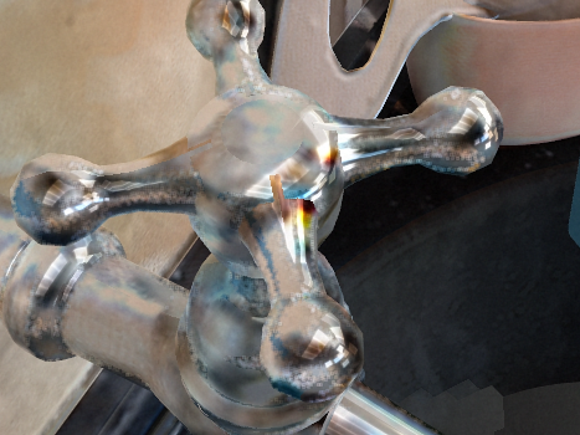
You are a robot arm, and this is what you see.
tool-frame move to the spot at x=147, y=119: 28 mm left, then 34 mm down, then 129 mm forward
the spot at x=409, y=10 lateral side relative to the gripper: right
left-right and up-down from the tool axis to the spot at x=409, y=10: 49 mm right, then 14 mm down
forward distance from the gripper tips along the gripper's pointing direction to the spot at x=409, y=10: 176 mm
